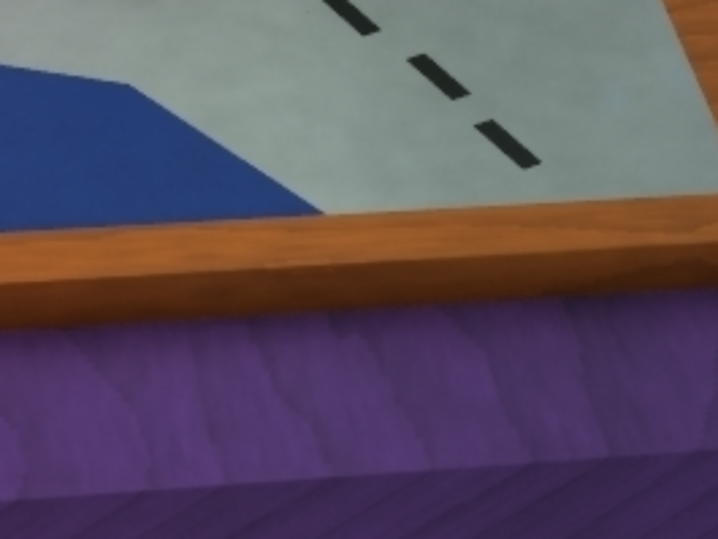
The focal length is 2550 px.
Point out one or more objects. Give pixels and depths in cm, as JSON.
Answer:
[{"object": "map", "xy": [312, 142], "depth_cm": 20.7}]

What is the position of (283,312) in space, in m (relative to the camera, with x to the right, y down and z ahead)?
(-0.006, 0.003, 0.197)

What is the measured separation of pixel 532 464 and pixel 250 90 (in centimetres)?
4.4

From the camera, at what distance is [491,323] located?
0.650 ft

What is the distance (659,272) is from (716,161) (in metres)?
0.01

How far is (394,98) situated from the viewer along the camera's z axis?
21.2cm

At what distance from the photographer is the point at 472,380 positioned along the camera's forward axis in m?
0.19

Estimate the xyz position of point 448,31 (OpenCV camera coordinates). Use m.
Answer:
(0.008, -0.021, 0.220)

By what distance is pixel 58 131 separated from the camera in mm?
206

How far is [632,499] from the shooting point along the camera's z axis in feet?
0.62

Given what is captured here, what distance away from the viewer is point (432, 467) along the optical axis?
18.5cm

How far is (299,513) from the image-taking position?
0.19m

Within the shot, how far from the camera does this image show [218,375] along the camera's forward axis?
19.2cm

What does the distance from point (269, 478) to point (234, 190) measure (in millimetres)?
28

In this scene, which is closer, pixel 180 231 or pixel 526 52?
pixel 180 231
